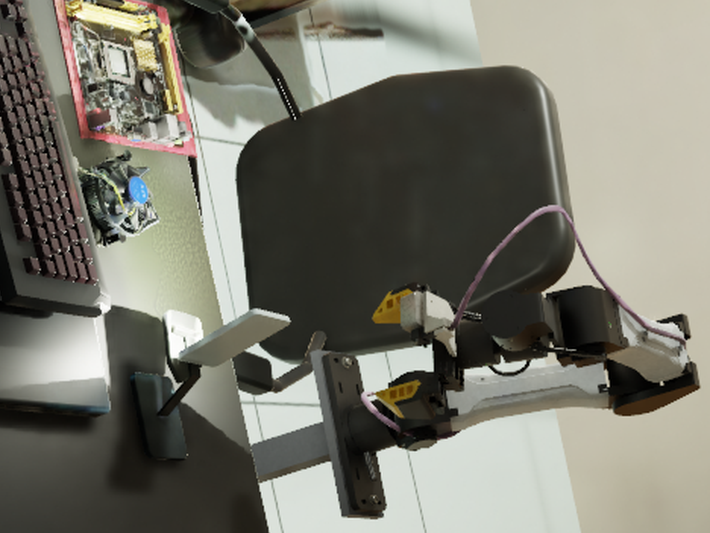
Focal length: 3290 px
Prompt: If I'm looking through this camera, how far away is the phone stand @ (153, 394) (feet)? Number only.
Response: 12.3

Prompt: Depth estimate for point (644, 410), please. (Unit: feet) Number only.
Response: 13.1

Prompt: Tell me how far into the scene the cpu cooler fan @ (117, 182) sits, measured from the camera. (Unit: feet) Number only.
Response: 12.3

Prompt: What depth would a depth sensor at the camera report for the black keyboard @ (44, 204) (feet)? Number only.
Response: 11.7

